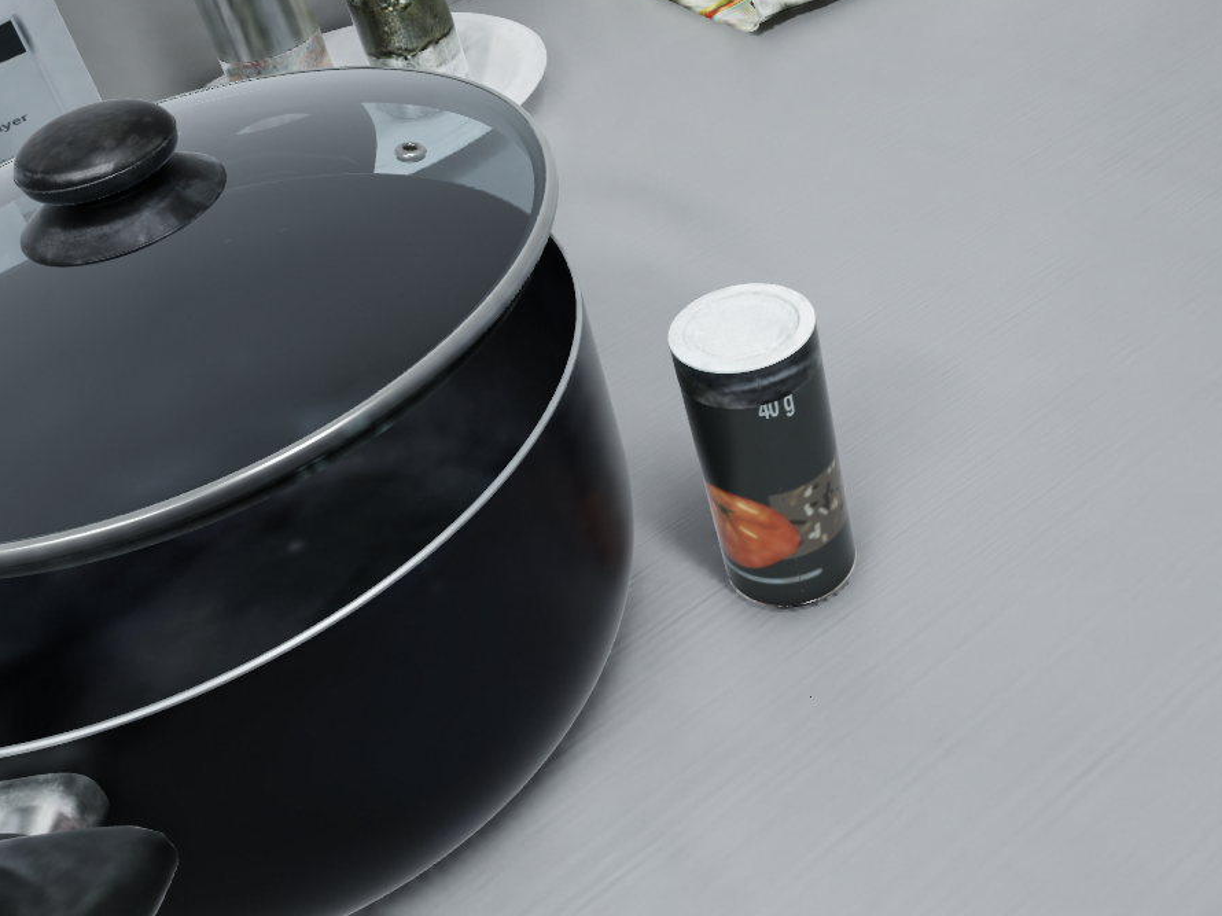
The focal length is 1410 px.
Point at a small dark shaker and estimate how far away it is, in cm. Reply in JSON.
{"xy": [746, 463], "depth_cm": 38.6}
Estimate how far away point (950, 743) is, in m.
0.371
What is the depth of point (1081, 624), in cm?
39.4
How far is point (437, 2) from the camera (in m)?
0.738
